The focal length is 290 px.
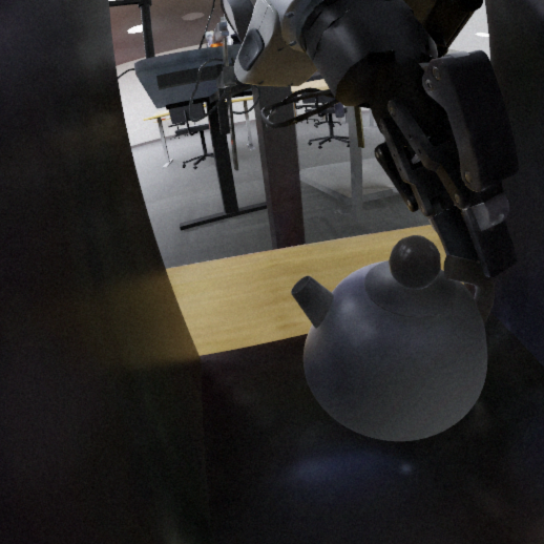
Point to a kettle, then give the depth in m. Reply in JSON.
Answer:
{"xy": [363, 380], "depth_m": 0.140}

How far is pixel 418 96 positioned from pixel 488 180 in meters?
0.052

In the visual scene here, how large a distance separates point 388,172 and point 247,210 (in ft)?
4.996

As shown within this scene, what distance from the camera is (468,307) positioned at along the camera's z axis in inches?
5.55

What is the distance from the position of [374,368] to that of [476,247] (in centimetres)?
8.0

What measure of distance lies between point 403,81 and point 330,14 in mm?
56

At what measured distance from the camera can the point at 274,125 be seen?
24.8cm

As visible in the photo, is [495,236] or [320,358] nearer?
[495,236]

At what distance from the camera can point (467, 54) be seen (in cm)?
7.4

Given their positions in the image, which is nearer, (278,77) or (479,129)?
(479,129)

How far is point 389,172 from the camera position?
0.640 feet

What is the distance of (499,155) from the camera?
3.51 inches

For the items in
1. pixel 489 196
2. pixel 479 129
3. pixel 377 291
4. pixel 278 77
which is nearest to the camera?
pixel 479 129

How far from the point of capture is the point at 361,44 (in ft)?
0.365

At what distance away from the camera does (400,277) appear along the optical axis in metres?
0.144

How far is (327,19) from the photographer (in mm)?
115

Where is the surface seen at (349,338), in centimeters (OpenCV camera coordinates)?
(4.1, 3.5, 14.9)

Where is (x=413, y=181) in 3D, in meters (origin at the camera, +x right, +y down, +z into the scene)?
(0.085, -0.055, 0.158)
